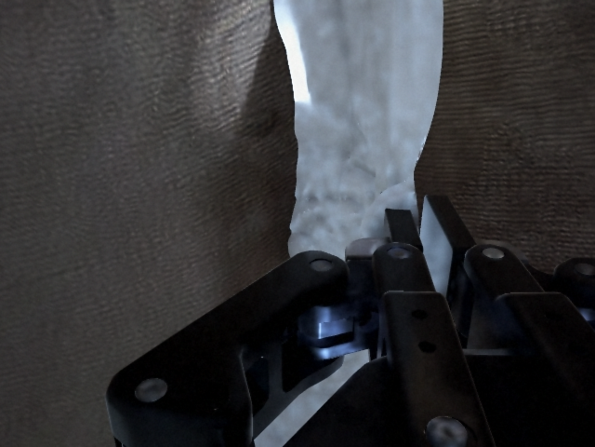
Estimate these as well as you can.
I need the actual distance from pixel (297,191) to pixel (479,5), not the on-screen one.
Answer: around 15.6 centimeters
I need the actual distance from pixel (256,418) to pixel (398,71), not the on-screen one.
Answer: around 11.7 centimeters
I need the actual distance from pixel (101,318) to pixel (37,291), not the on-screen one.
Answer: around 3.7 centimeters
Range to pixel (256,418)?
Answer: around 10.7 centimeters
